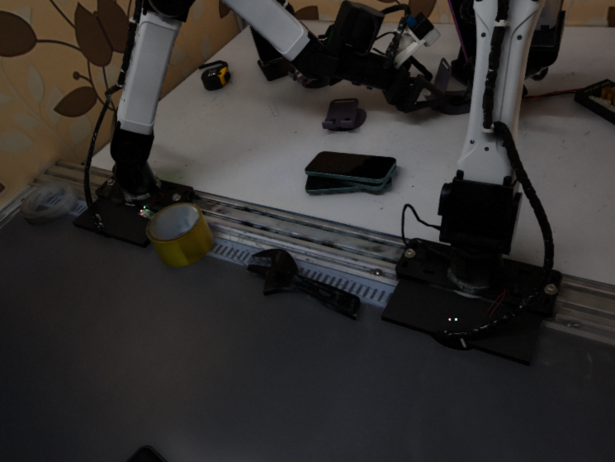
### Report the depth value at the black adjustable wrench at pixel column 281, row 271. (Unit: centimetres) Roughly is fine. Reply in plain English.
Around 75 centimeters.

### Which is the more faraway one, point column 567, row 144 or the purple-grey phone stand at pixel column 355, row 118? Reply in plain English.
The purple-grey phone stand at pixel column 355, row 118 is further away.

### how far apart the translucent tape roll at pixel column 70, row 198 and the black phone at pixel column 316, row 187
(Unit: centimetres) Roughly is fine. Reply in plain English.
Around 48 centimeters, point to point.

